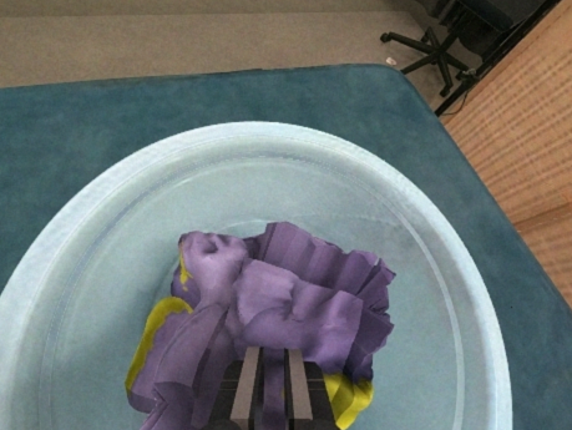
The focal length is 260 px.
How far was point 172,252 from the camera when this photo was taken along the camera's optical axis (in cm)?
20.8

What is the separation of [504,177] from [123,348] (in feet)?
3.60

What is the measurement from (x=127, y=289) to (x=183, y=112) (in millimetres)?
195

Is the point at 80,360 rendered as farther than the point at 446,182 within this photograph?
No

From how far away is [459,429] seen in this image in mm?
144

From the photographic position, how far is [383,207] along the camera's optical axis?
19.6 centimetres

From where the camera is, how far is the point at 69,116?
0.25m

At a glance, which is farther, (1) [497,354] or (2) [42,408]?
(1) [497,354]

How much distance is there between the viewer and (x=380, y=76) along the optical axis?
0.38 metres

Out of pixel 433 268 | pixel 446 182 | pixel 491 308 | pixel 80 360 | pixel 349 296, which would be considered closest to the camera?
pixel 349 296

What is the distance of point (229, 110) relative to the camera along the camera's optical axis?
0.967 ft

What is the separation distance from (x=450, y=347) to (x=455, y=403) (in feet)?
0.10

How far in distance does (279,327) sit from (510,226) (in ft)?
1.15

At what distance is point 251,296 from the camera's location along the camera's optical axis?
10.3 cm

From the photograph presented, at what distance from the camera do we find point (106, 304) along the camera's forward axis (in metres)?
0.15

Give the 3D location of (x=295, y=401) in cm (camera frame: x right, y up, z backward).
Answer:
(0.3, -5.5, -7.7)

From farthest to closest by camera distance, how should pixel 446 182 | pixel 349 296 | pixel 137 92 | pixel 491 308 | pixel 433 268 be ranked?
1. pixel 446 182
2. pixel 137 92
3. pixel 433 268
4. pixel 491 308
5. pixel 349 296

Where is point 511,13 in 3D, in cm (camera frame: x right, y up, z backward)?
(107.2, 96.2, -126.1)

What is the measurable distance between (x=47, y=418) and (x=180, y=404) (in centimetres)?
5.6

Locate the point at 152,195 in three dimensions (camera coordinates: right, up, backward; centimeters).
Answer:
(-8.3, 1.3, -15.9)

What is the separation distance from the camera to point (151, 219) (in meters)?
0.17

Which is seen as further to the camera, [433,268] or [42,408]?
[433,268]

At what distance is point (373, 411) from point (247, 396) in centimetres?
15.5
